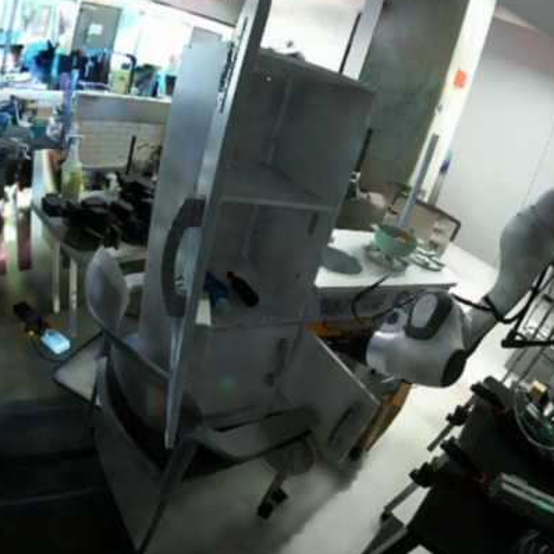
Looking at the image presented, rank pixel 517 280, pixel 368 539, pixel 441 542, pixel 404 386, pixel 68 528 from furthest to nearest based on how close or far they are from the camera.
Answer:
1. pixel 404 386
2. pixel 368 539
3. pixel 68 528
4. pixel 517 280
5. pixel 441 542

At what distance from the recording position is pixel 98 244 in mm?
1075

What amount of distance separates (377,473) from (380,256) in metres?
0.99

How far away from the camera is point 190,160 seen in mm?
599

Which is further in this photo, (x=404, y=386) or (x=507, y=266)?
(x=404, y=386)

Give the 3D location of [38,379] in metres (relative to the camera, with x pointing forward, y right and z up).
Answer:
(1.314, -0.966, -0.408)

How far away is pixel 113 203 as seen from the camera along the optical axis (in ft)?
4.38

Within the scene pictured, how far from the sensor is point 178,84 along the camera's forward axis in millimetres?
665

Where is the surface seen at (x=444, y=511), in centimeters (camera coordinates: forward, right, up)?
(49.4, 27.2, -36.8)

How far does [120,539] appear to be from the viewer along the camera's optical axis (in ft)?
2.24

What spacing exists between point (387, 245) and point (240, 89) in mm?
737

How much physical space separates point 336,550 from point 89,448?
874mm

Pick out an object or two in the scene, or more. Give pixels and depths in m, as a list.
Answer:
- open door (319,379): 0.745 m
- black container (82,525): 0.679 m
- spray bottle (70,180): 1.382 m
- green bowl (380,237): 0.935 m

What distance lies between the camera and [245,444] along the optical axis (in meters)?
0.65

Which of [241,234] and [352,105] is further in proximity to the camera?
[241,234]

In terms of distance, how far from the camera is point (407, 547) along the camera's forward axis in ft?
2.53

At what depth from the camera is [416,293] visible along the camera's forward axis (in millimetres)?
933

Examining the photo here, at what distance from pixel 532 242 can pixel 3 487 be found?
4.076ft
